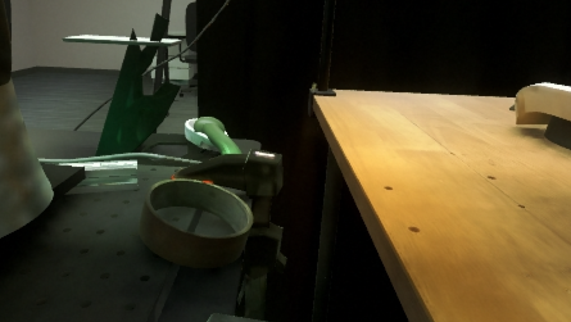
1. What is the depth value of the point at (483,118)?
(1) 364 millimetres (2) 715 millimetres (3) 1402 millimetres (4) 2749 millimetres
(2) 715 millimetres
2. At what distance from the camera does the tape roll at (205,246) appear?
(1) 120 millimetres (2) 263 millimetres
(2) 263 millimetres
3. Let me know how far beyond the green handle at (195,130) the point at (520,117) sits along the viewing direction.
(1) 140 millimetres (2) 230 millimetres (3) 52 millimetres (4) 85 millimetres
(1) 140 millimetres
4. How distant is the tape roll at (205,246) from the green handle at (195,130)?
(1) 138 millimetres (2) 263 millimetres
(2) 263 millimetres
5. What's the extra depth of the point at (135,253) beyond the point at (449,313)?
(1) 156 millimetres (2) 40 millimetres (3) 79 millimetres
(2) 40 millimetres
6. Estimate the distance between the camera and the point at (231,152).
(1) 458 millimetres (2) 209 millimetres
(1) 458 millimetres
